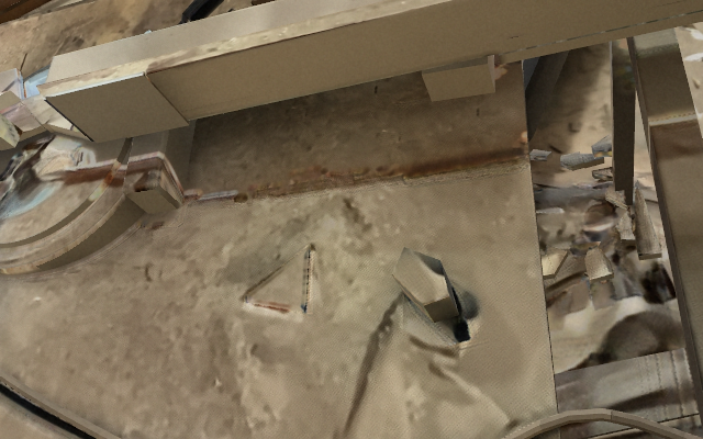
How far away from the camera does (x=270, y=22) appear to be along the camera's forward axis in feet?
2.60

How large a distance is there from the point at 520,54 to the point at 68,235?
53.8 cm

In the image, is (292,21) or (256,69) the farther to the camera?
(292,21)

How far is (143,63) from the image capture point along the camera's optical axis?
729 millimetres

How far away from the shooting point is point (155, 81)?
2.389 feet

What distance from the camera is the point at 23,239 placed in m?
0.79

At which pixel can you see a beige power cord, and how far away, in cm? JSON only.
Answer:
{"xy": [589, 416], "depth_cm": 54.8}

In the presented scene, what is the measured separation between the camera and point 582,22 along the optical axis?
64.3 cm

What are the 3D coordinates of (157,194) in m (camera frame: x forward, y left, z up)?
(0.778, 0.222, 0.028)

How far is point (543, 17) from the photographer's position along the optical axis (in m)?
0.64

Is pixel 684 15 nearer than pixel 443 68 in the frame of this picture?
Yes

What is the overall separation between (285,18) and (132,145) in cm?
23.4

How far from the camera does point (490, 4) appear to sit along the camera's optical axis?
62.6 centimetres

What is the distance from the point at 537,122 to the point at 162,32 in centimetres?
94.1

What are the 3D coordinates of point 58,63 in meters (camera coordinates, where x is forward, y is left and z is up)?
(0.895, 0.385, 0.206)

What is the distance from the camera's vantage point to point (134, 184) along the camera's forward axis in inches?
30.47

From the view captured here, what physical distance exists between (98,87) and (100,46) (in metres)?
0.18

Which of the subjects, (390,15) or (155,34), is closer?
(390,15)
